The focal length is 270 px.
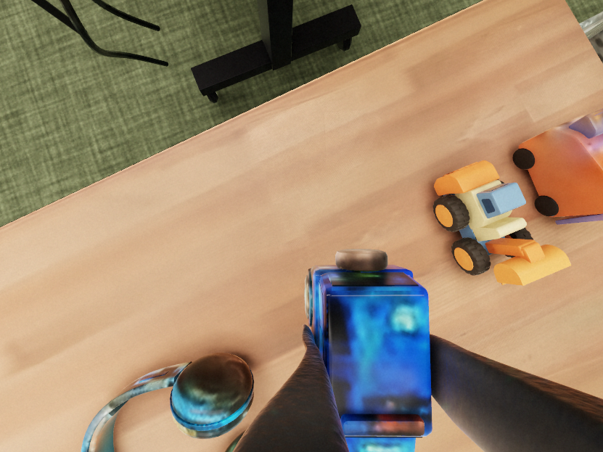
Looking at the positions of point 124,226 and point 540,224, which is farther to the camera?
point 540,224

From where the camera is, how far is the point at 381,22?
2.503 feet

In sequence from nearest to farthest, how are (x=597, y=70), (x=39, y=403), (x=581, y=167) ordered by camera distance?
(x=581, y=167), (x=39, y=403), (x=597, y=70)

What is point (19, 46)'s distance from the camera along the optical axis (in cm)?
71.0

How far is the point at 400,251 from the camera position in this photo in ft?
0.884

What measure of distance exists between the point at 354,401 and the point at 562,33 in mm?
407

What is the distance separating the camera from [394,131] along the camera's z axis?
0.899 ft

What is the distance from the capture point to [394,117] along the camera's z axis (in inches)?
10.82

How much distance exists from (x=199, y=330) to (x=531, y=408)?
250mm

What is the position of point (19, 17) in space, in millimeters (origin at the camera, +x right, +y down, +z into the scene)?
(-815, -606, 713)

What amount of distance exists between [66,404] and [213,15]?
92.0 cm

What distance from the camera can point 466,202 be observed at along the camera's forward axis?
0.787 feet

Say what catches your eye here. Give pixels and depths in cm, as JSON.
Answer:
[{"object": "toy tractor", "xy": [482, 222], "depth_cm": 23.1}]

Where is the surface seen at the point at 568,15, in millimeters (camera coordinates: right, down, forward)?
(276, -219, 288)

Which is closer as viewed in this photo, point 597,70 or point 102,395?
point 102,395

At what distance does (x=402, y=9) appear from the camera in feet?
2.518

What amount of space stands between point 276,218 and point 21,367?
28.4cm

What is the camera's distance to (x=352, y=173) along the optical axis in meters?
0.270
